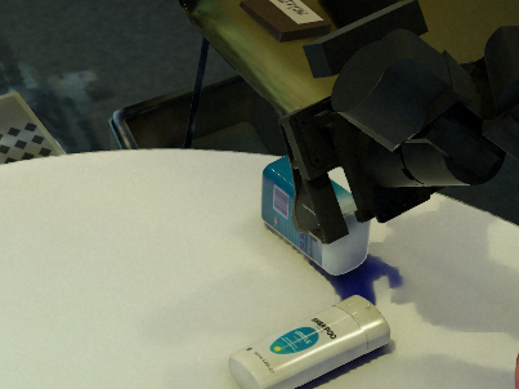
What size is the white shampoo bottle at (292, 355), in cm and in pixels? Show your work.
Physical size ≈ 10.2 cm
Edges: (237, 383), (358, 324)
Size in pixels = √((358 − 237)² + (383 − 324)²) = 135 px
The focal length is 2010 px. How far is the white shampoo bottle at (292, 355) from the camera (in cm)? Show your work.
Depth = focal length × physical size ÷ size in pixels = 2010 × 10.2 ÷ 135 = 151.9 cm
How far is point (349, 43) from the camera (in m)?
1.430
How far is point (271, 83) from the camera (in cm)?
238.6
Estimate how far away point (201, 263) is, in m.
1.602
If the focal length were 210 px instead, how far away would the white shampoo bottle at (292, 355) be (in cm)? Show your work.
Depth = focal length × physical size ÷ size in pixels = 210 × 10.2 ÷ 135 = 15.9 cm
